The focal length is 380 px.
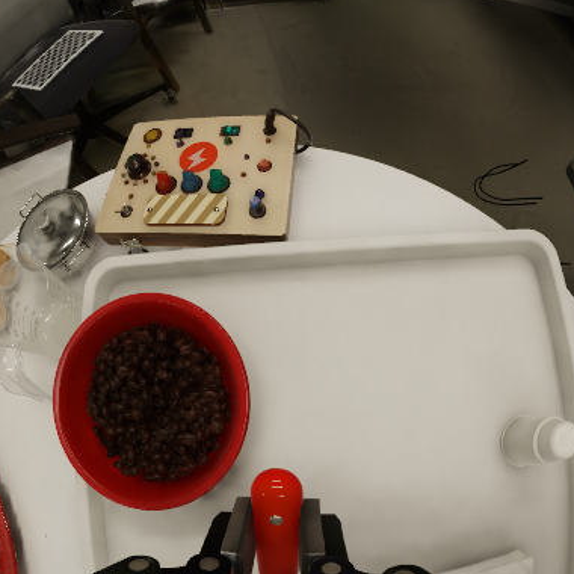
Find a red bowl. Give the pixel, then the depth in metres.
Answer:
(79, 440), 0.252 metres

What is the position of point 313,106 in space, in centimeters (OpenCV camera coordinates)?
(10.2, -72.4, 139.6)

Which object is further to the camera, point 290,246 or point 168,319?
point 290,246

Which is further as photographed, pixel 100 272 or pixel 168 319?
pixel 100 272

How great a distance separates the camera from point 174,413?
0.27 m

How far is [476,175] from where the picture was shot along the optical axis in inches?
48.31

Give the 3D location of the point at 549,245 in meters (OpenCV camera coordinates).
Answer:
(0.249, -0.039, 0.298)

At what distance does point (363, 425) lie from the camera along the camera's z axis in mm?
285

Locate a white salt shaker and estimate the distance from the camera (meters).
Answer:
(555, 440), 0.201 meters

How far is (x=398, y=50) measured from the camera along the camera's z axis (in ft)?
4.99

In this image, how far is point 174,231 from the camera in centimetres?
33.4

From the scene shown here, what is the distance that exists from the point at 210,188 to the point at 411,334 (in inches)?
8.93

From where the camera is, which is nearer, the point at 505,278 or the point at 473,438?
the point at 473,438

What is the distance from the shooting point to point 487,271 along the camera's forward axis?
1.062 ft

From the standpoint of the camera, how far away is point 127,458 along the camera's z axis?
0.26 meters

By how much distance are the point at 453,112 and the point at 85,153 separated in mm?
1582

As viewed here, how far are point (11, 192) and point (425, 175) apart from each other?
53.18 inches

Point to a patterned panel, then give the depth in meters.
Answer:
[37,79], 0.896 meters

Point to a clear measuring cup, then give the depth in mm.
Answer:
(21, 302), 309 mm

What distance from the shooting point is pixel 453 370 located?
29.4 centimetres

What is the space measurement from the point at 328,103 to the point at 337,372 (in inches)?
53.87
